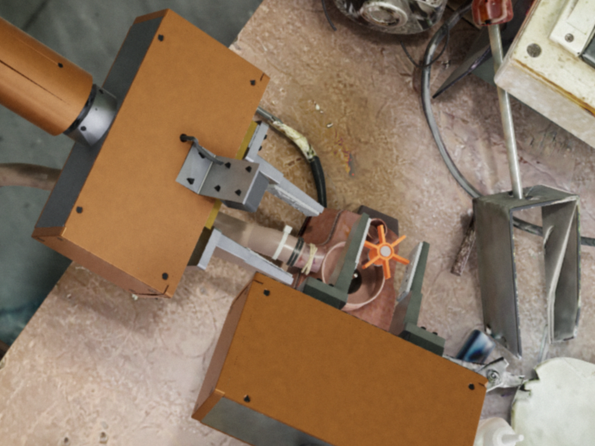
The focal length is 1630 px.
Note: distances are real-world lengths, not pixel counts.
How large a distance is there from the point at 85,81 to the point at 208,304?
22.2 cm

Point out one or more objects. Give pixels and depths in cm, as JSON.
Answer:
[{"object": "power cord", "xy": [323, 198], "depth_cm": 114.2}, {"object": "grey metal bracket", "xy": [499, 310], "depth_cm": 113.2}, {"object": "rusty metal rod", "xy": [461, 252], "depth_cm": 116.2}, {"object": "orange impeller", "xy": [386, 252], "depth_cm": 101.5}]

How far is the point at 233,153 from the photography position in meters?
1.00

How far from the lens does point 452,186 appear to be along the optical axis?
117.8cm

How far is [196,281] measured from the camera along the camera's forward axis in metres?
1.12

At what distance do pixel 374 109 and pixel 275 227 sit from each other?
0.383 ft

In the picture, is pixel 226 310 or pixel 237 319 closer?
pixel 237 319

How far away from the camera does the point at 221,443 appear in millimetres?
1099

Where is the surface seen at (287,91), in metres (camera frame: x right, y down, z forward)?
(-0.007, -0.094, 1.159)

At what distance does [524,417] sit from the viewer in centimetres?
113.9

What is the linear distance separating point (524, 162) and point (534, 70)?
0.528 ft

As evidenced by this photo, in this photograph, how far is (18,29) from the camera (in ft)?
3.08

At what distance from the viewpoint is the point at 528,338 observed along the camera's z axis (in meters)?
1.17

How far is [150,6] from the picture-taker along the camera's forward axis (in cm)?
199.0

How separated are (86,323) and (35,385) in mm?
53

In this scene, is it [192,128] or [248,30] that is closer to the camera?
[192,128]

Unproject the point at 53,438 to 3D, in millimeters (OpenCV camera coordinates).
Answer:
(-161, 142, 1071)
